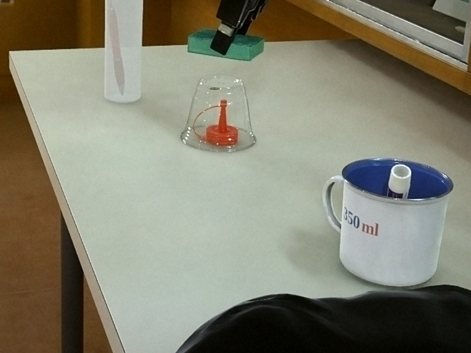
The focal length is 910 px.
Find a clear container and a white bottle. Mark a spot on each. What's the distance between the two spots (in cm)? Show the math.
Clear container: pixel (209, 130), depth ~ 111.2 cm
White bottle: pixel (124, 40), depth ~ 125.4 cm
Difference across the image ~ 16.5 cm
Depth difference = 125.4 - 111.2 = 14.2 cm
Total distance = sqrt(difference across the image**2 + depth difference**2) = sqrt(16.5**2 + 14.2**2) = 21.8 cm
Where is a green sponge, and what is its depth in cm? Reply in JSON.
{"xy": [243, 49], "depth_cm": 107.8}
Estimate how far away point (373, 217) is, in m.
0.786
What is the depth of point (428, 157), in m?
1.120
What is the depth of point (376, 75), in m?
1.472
